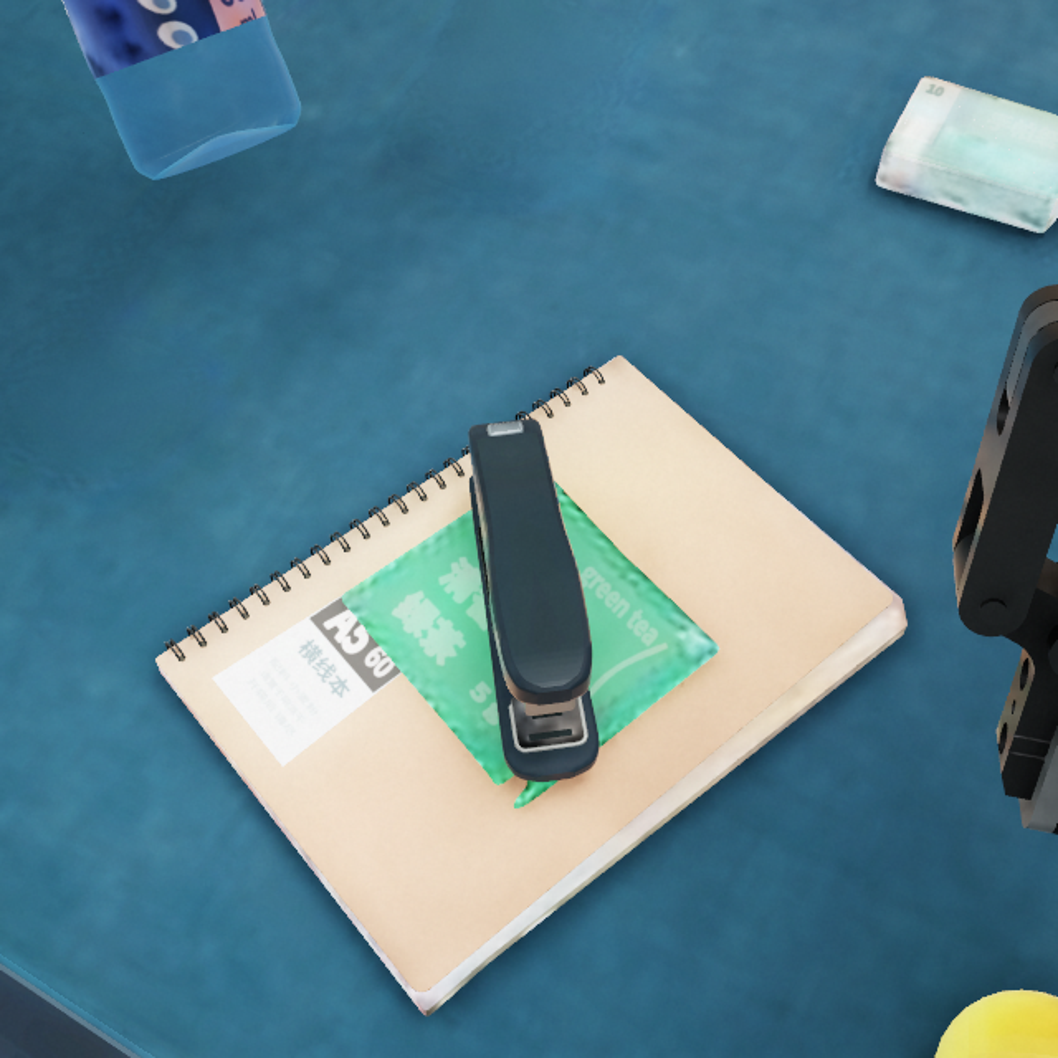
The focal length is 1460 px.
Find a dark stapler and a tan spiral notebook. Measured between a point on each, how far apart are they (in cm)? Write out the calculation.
Dark stapler: pixel (528, 586), depth ≈ 45.0 cm
Tan spiral notebook: pixel (285, 690), depth ≈ 49.0 cm
Gap in the image plane ≈ 8.9 cm
Depth gap = 49.0 - 45.0 = 4.0 cm
Total distance = sqrt(gap in the image plane^2 + depth gap^2) = sqrt(8.9^2 + 4.0^2) = 9.8 cm
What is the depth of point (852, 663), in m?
0.498
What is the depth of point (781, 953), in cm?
44.9
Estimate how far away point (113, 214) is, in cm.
62.7
